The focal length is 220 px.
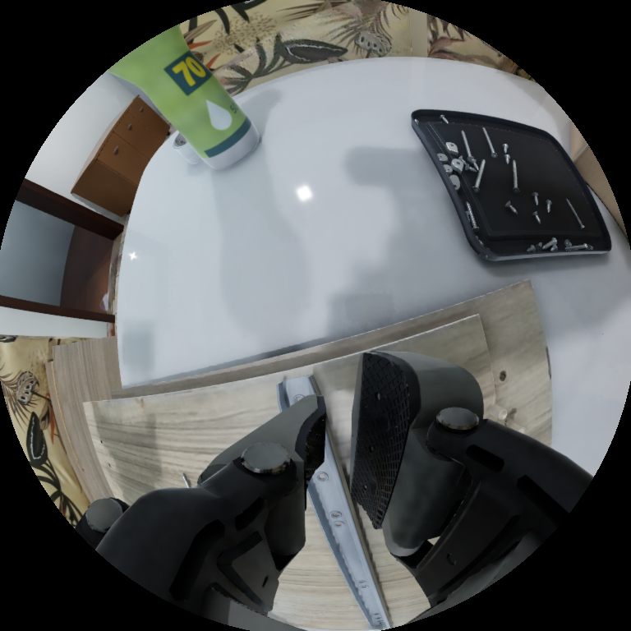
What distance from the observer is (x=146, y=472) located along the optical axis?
0.423ft

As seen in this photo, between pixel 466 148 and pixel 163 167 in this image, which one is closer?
pixel 466 148

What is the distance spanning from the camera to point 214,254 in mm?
176

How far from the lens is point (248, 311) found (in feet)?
0.525

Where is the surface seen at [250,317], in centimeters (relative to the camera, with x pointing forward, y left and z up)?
(15.9, 4.8, -0.2)

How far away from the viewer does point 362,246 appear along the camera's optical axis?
5.72 inches

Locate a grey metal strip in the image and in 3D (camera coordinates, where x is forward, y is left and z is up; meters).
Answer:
(353,553), at (0.087, -0.026, -0.162)

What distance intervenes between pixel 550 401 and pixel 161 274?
36.1 centimetres

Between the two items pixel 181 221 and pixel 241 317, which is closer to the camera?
pixel 241 317

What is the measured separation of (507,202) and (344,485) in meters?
0.224

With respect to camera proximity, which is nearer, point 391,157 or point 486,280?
point 486,280

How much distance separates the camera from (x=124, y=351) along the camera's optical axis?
200 mm

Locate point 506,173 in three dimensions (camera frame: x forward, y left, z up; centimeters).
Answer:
(11.3, -16.7, 12.4)

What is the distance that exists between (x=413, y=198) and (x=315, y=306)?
4.38 inches

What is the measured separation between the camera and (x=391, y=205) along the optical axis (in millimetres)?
144

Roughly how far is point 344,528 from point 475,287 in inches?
7.06

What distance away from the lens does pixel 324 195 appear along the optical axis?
0.157 m

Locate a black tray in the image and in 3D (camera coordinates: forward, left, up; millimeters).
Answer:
(496, 186), at (116, -148, 106)

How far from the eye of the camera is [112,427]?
0.145 meters
